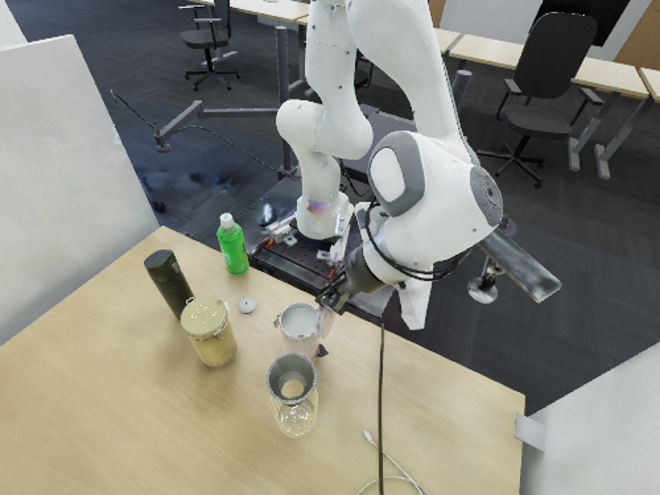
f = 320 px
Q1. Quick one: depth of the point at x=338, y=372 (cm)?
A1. 76.9 centimeters

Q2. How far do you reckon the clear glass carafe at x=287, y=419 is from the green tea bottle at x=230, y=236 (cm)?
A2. 46.9 centimeters

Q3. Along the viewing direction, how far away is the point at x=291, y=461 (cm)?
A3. 64.3 centimeters

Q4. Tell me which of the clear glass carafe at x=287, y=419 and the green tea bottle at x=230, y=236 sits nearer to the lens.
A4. the clear glass carafe

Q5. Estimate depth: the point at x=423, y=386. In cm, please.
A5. 75.9 centimeters

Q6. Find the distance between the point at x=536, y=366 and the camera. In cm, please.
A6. 160.0 centimeters

